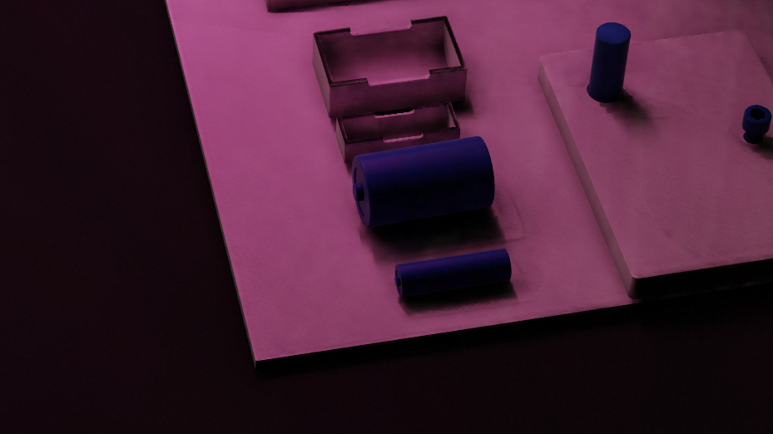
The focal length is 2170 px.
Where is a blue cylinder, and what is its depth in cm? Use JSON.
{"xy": [614, 39], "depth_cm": 99.9}
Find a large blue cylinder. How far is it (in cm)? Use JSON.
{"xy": [470, 170], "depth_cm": 96.2}
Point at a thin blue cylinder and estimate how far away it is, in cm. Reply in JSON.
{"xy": [436, 271], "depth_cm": 93.8}
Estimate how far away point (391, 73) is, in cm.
104.8
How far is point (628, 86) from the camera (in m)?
1.031
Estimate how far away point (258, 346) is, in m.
0.920
